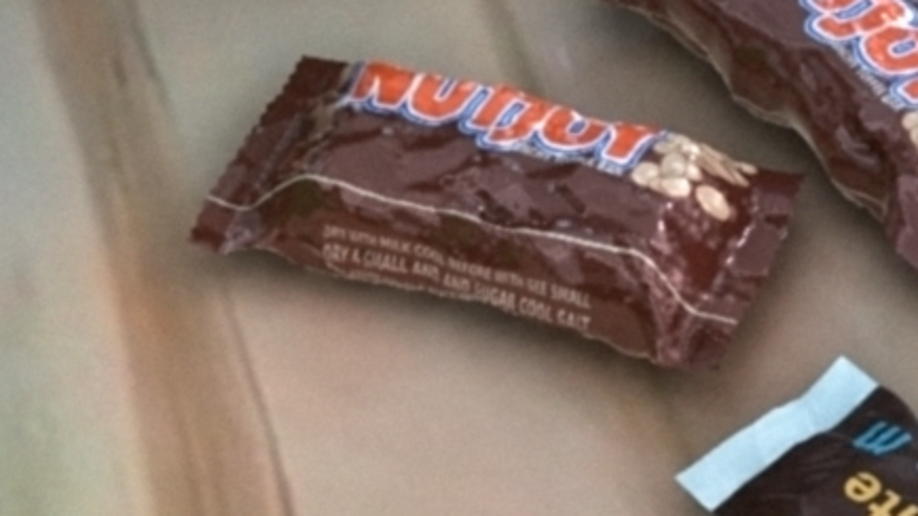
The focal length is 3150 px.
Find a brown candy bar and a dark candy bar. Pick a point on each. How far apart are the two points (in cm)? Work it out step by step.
Brown candy bar: pixel (409, 140), depth ≈ 47.9 cm
Dark candy bar: pixel (845, 489), depth ≈ 43.2 cm
Offset in the image plane ≈ 7.7 cm
Depth offset = 47.9 - 43.2 = 4.7 cm
Total distance = √(offset in the image plane² + depth offset²) = √(7.7² + 4.7²) = 9.0 cm
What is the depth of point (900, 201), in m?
0.472
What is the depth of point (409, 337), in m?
0.476
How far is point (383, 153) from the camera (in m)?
0.477
